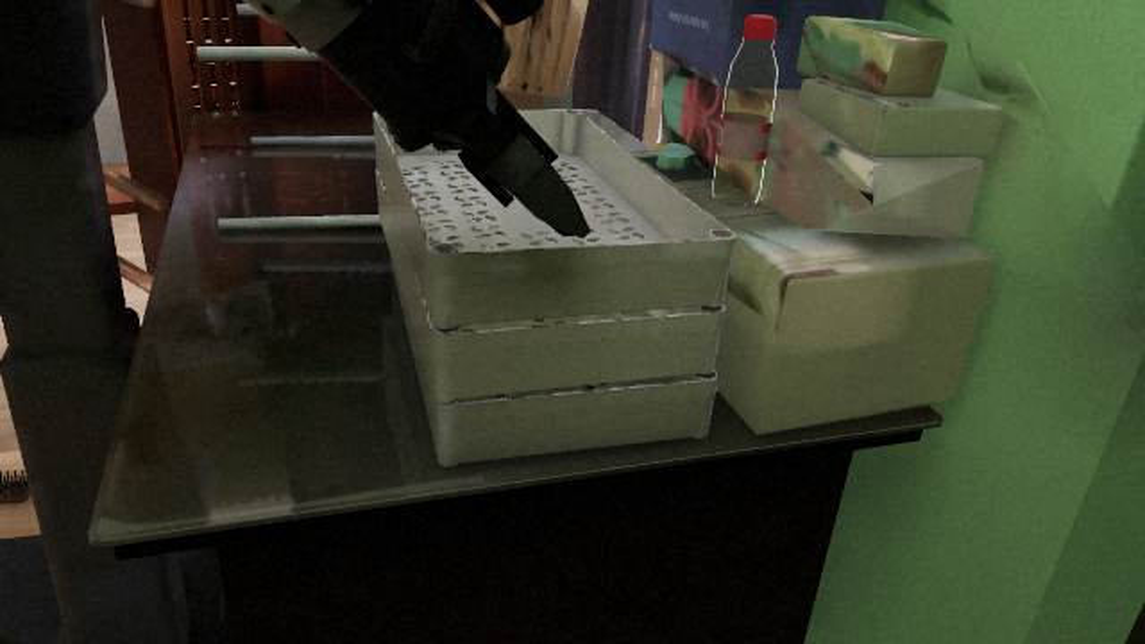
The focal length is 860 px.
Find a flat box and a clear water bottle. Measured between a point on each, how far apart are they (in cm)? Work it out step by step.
Flat box: at (838, 104), depth ≈ 63.8 cm
Clear water bottle: at (761, 68), depth ≈ 65.9 cm
Difference across the image ≈ 6.2 cm
Depth difference = 65.9 - 63.8 = 2.1 cm
Total distance = sqrt(difference across the image^2 + depth difference^2) = sqrt(6.2^2 + 2.1^2) = 6.5 cm
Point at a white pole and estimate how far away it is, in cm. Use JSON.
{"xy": [294, 220], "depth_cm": 93.6}
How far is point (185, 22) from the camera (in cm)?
138.4
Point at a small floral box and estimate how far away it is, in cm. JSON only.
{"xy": [904, 68], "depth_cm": 60.3}
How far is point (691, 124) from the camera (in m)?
0.822
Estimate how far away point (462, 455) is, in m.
0.576
